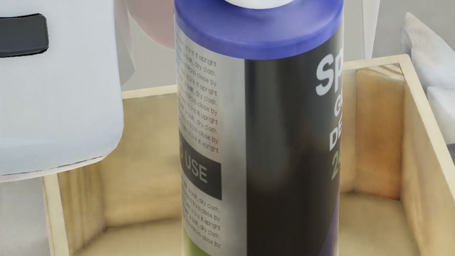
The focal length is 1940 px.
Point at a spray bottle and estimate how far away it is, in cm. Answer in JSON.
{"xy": [242, 137], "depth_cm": 56.6}
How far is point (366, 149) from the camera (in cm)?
68.9
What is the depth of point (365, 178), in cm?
69.8
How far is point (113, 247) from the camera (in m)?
0.684
